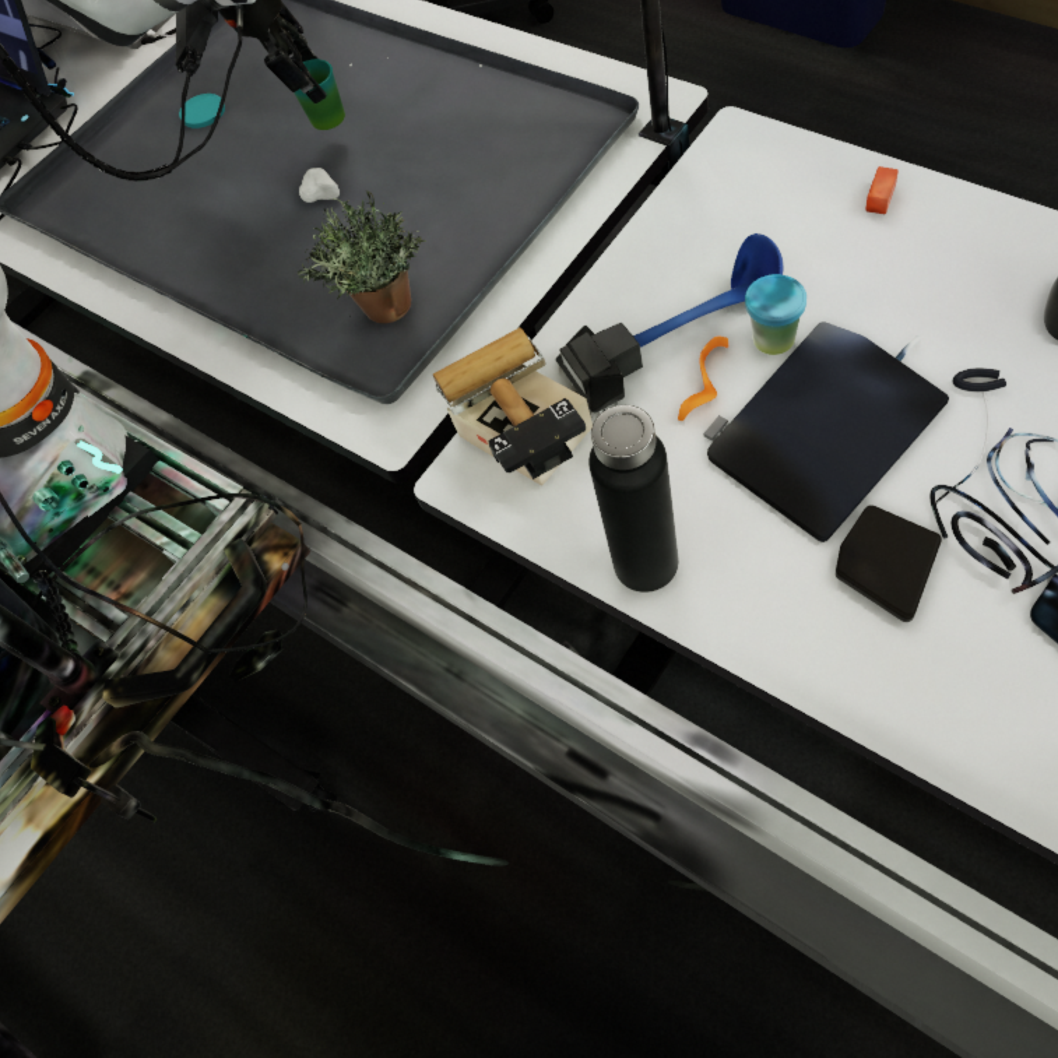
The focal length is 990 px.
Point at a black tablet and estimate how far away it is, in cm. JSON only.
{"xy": [807, 426], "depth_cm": 116.0}
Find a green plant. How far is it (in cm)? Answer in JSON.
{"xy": [368, 271], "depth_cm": 121.8}
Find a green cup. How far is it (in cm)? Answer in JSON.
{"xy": [324, 115], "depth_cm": 143.9}
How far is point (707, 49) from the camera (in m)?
2.68
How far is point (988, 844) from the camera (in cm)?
162.1
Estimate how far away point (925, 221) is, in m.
1.30
